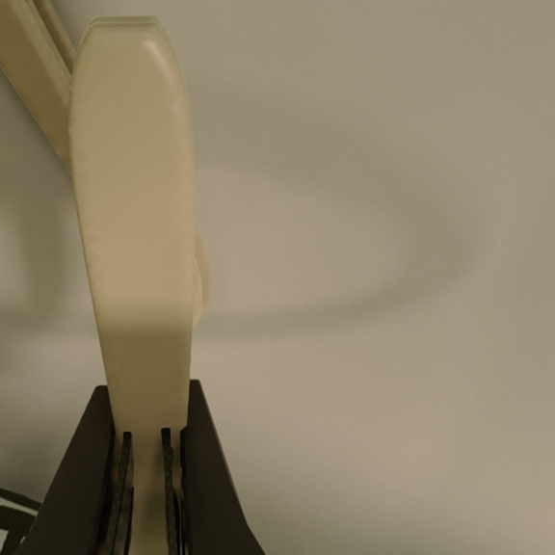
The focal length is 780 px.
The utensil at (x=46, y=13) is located 9.4 centimeters from the end effector's fingertips.
